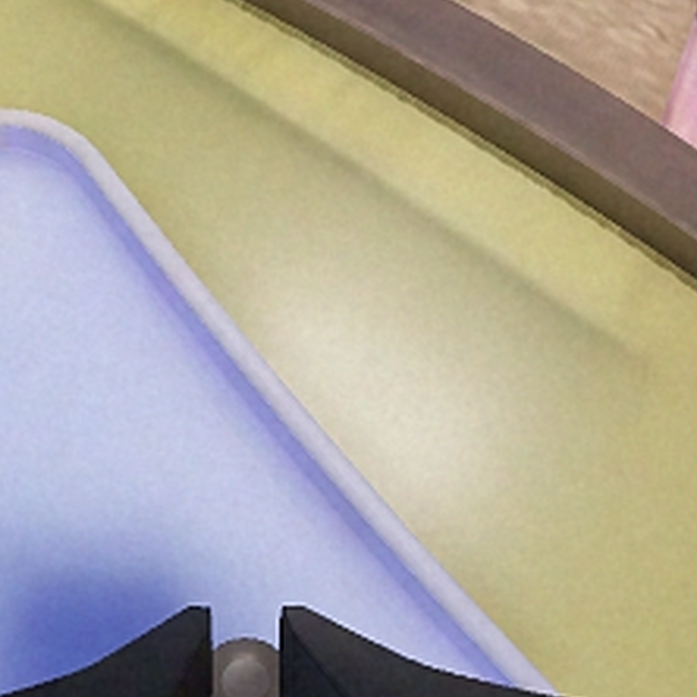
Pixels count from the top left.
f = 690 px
Of pixel x=265, y=437 and pixel x=660, y=73, which lies nearer to the camera?
Pixel x=265, y=437.
Pixel x=54, y=334 is how far from the camera? No need to be exact.
5 inches.
How much is the distance from pixel x=54, y=334 to pixel x=221, y=500? No need to be exact.
2 inches.
Tell me how far into the scene pixel x=4, y=428 sits, measured from the camera. No need to be exact.
5 inches.
